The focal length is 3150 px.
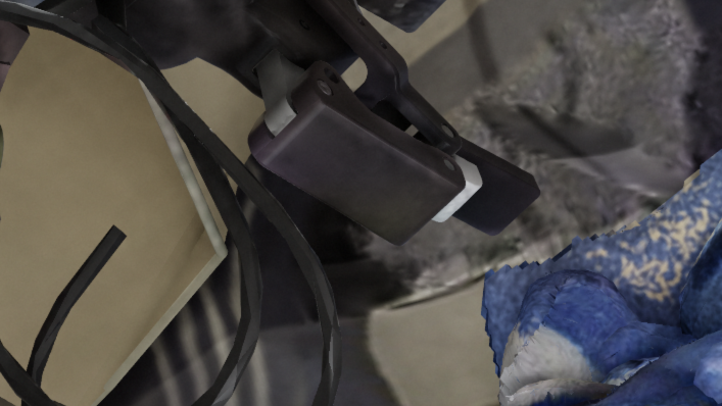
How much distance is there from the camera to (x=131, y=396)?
1344 millimetres

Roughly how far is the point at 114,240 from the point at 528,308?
0.29m

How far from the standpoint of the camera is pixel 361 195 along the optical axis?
868 millimetres

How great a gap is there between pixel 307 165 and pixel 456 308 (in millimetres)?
484

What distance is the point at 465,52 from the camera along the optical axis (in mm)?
1436

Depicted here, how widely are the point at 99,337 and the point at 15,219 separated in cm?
8.6

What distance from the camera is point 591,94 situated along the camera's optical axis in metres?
1.40

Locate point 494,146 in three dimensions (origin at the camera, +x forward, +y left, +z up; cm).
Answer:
(138.6, -5.9, 2.5)

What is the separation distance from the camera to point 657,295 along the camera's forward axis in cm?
110.5

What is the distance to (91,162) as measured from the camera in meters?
1.42

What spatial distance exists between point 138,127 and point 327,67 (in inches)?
22.47

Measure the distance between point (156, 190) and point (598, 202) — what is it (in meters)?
0.20

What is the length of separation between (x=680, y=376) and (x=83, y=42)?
33.6 cm

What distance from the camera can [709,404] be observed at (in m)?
1.05

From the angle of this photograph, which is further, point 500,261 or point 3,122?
point 3,122

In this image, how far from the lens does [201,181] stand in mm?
1327

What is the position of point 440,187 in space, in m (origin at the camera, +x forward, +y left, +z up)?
(0.871, -0.022, 0.004)

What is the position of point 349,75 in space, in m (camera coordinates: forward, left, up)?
(1.466, 0.005, 0.059)

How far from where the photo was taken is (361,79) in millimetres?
1464
